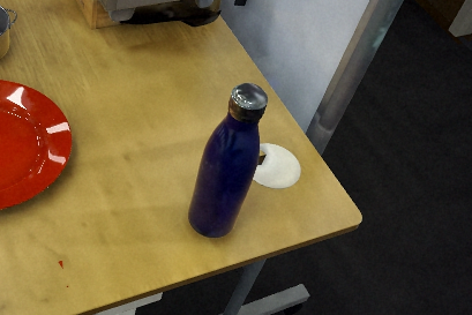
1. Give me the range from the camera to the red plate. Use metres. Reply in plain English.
Its depth is about 0.963 m.
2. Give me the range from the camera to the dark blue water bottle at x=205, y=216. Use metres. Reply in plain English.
Its depth is about 0.863 m.
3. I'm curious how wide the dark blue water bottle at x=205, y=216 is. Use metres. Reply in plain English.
Just about 0.071 m.
